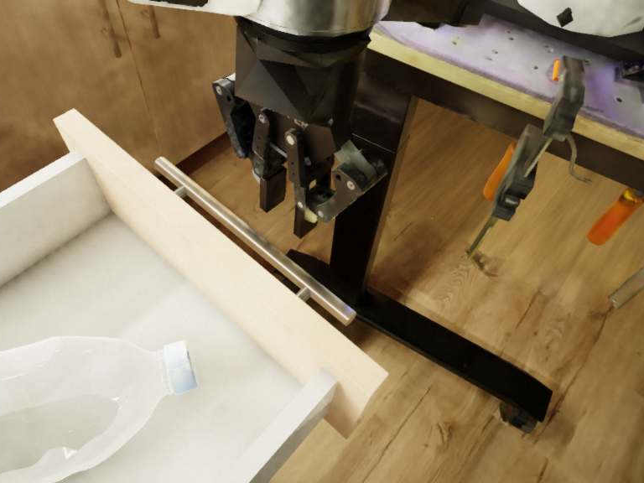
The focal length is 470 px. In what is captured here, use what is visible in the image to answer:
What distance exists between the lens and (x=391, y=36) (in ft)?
1.554

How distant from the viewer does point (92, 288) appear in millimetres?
370

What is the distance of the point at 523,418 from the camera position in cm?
101.1

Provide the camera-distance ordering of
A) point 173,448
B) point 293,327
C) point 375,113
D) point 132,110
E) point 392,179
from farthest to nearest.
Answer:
1. point 132,110
2. point 392,179
3. point 375,113
4. point 173,448
5. point 293,327

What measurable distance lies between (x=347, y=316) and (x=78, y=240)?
0.236m

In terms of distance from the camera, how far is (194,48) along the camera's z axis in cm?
107.9

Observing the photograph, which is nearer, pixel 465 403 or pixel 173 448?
pixel 173 448

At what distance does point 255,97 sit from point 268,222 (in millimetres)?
1054

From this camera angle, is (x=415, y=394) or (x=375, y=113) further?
(x=415, y=394)

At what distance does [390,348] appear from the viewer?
1132mm

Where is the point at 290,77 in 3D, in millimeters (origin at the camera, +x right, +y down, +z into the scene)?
(-16, -86, 247)

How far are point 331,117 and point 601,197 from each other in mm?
1451

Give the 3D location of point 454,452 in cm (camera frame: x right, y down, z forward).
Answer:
(28.2, 45.1, 101.1)

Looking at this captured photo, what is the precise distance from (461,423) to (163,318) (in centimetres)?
87.9

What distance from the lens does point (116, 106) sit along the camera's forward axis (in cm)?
101.0

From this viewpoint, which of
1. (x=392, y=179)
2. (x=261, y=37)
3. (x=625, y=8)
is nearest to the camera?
(x=261, y=37)

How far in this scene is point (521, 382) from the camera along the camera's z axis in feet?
3.286

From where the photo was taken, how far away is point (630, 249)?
4.401 feet

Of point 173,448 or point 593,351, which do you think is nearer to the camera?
point 173,448

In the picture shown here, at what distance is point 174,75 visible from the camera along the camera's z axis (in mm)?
1083

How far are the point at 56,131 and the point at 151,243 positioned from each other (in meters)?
0.702

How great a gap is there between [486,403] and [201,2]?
107.3 cm

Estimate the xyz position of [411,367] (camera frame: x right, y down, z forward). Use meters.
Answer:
(0.209, 0.296, 1.109)
